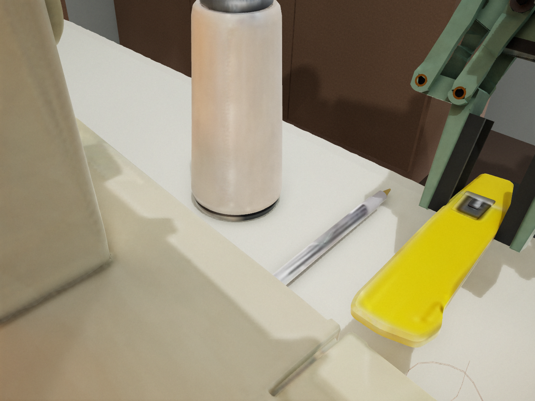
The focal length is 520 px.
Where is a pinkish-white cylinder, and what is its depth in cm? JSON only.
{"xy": [242, 57], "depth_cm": 25.3}
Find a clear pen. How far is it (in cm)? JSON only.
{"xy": [305, 260], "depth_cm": 27.8}
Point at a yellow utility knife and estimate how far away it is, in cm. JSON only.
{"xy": [424, 261], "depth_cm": 22.5}
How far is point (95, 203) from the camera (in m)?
0.157
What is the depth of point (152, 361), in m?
0.143
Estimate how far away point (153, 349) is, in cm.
14.6
